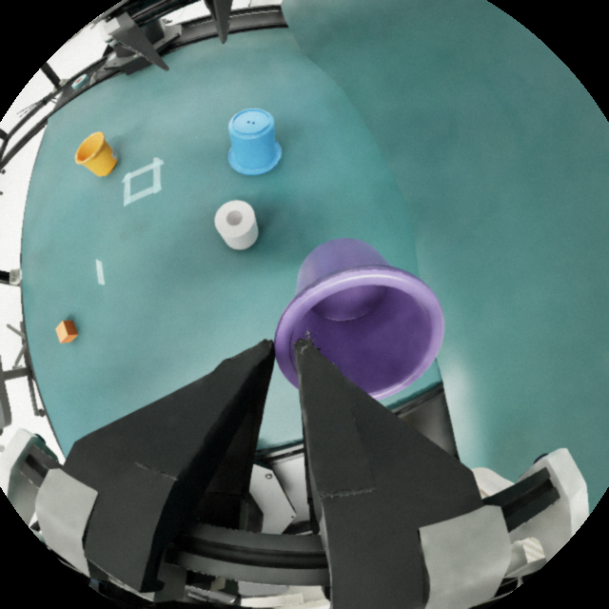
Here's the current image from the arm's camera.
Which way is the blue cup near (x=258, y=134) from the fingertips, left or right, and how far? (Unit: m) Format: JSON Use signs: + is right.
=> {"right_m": -0.044}
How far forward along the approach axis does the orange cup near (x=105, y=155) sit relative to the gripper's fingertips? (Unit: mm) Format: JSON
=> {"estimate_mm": 234}
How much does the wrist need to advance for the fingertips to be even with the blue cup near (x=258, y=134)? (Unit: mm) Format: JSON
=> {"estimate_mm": 214}
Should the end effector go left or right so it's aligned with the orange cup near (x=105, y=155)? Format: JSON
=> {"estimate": "left"}
